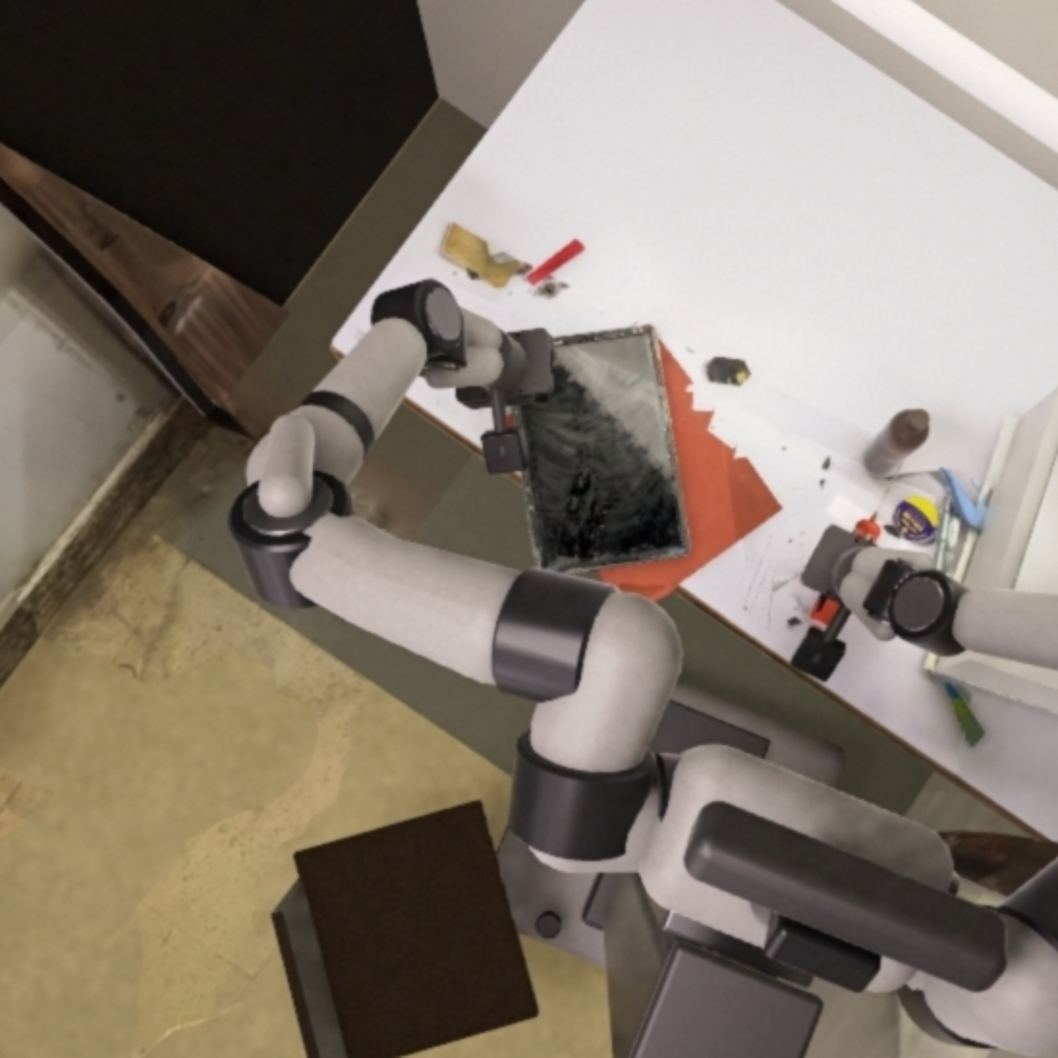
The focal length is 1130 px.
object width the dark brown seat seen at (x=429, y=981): 0.26 m
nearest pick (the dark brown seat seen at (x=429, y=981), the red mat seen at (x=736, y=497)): The red mat
